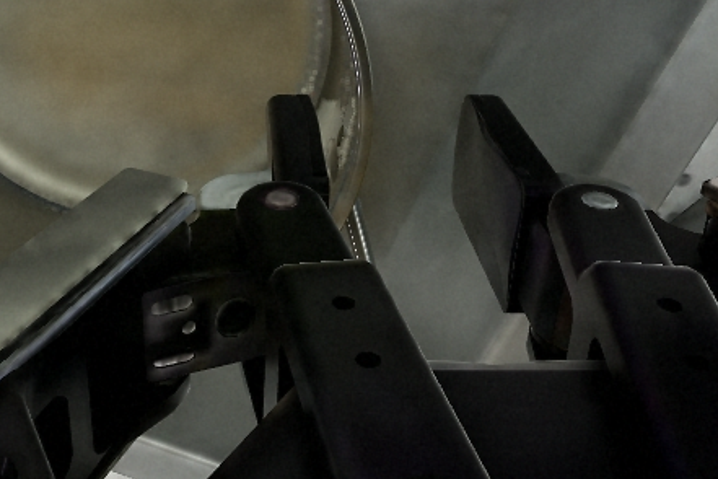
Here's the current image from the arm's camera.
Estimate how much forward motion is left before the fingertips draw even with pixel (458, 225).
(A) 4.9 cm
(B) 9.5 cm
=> (A) 4.9 cm
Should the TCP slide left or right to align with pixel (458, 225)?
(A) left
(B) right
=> (B) right
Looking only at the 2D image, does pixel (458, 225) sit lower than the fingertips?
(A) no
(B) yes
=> (B) yes
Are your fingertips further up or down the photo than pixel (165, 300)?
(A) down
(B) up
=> (B) up
